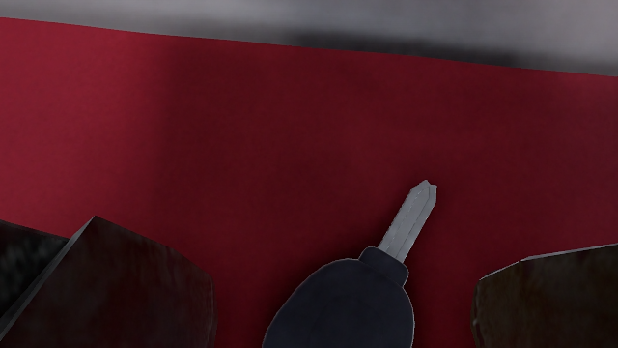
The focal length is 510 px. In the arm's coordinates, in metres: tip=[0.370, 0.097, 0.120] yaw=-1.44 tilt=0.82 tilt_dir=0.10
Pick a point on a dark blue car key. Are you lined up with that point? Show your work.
Dark blue car key: pixel (356, 293)
Going straight down, the gripper lands at: (331, 285)
Gap right in the picture ≈ 0.006 m
Gap up in the picture ≈ -0.002 m
Picture right, in the arm's axes = (cos(yaw), sin(yaw)) = (cos(-1.44), sin(-1.44)) = (0.130, -0.991)
Picture up, in the arm's axes = (-sin(yaw), cos(yaw)) = (0.991, 0.130)
Move = gap right × picture right + gap up × picture up = 0.006 × (0.130, -0.991) + (-0.002) × (0.991, 0.130) = (-0.001, -0.006) m
Target = tip + move = (0.370, 0.097) + (-0.001, -0.006) = (0.369, 0.091) m
Length of the move = √((-0.001)² + (-0.006)²) = 0.006 m
Lined up (within 0.02 m)? 0.006 < 0.02, so yes
